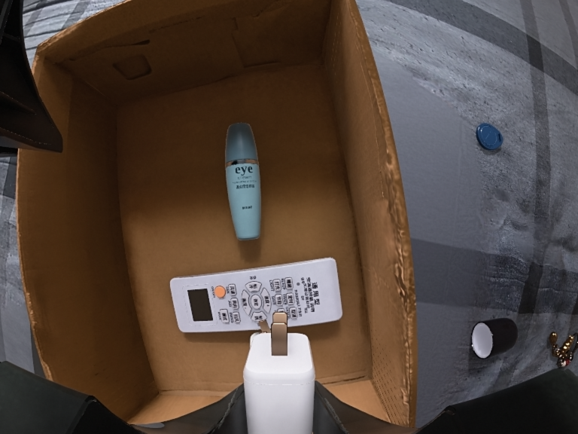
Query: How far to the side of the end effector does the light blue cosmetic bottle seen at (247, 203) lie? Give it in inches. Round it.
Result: Best guess: 1 inch left.
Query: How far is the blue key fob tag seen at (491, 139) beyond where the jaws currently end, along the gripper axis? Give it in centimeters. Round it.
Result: Looks like 16 centimeters.
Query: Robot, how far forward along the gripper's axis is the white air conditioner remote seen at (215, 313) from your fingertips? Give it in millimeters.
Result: Roughly 88 millimeters ahead of the tips.
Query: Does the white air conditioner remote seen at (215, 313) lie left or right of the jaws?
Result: Left, I think.
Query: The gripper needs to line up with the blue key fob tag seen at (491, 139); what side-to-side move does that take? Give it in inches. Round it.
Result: About 8 inches right.
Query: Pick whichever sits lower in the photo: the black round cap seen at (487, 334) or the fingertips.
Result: In the photo, the fingertips appear lower than the black round cap seen at (487, 334).
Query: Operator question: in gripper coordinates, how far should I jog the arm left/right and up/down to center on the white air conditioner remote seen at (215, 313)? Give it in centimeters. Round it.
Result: It's 5 centimeters left and 4 centimeters down in the gripper's frame.
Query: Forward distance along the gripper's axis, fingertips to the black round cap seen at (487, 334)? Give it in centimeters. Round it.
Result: About 8 centimeters along the axis.
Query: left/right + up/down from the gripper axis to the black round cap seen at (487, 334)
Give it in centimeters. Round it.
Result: The in-plane displacement from the gripper axis to the black round cap seen at (487, 334) amounts to 20 centimeters right and 8 centimeters down.
